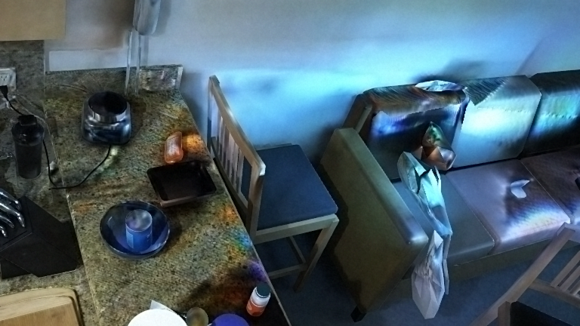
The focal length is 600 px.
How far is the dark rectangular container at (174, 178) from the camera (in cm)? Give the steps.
Physical span ≈ 18.6 cm
Edges: (153, 188), (209, 176)
Span in the image = sqrt((209 - 153)^2 + (188 - 176)^2) = 57 px
Distance = focal length * physical span / span in the image = 600 * 18.6 / 57 = 195.8 cm
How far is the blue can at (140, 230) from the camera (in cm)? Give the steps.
Physical span ≈ 6.8 cm
Edges: (126, 230), (151, 230)
Span in the image = 151 - 126 = 25 px
Distance = focal length * physical span / span in the image = 600 * 6.8 / 25 = 163.2 cm
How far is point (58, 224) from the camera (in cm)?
173.7
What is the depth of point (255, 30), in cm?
221.5
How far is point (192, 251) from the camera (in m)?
1.768
